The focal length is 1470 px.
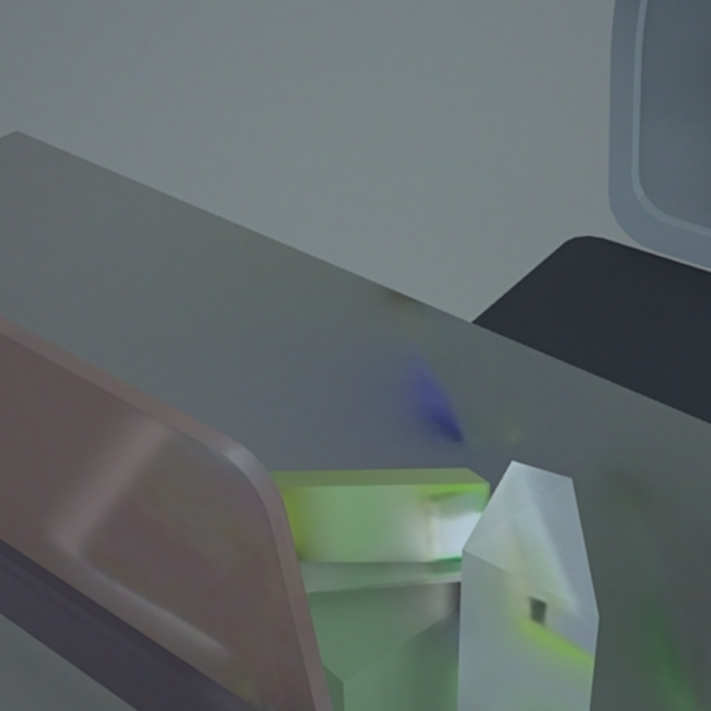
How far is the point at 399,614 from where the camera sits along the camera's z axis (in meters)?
0.93

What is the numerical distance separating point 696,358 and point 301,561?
1.07 metres

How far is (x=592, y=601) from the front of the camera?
2.512 ft

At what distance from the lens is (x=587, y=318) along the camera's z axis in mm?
1961

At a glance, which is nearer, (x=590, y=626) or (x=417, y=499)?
(x=590, y=626)

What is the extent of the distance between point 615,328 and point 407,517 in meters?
1.09

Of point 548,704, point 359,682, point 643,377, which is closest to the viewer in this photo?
point 548,704

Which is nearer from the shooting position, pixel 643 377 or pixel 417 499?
pixel 417 499

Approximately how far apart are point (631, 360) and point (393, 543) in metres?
1.02

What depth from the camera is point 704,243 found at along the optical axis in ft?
6.74

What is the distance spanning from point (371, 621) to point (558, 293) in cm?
114.5

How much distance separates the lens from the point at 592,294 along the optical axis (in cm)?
200.8

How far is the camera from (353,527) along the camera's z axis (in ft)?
2.98

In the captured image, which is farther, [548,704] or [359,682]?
[359,682]

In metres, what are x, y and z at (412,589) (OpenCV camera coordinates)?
(0.037, 0.151, 0.949)

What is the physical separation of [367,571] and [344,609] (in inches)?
1.35

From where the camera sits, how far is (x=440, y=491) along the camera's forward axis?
0.90 metres

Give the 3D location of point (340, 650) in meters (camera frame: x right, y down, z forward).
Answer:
(-0.009, 0.182, 0.906)

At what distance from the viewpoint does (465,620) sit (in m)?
0.83

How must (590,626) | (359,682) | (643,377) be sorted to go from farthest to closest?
(643,377)
(359,682)
(590,626)

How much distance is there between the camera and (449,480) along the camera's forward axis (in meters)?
0.90

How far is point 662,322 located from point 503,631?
3.933 feet

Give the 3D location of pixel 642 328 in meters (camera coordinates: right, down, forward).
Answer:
(0.377, -0.036, 1.939)
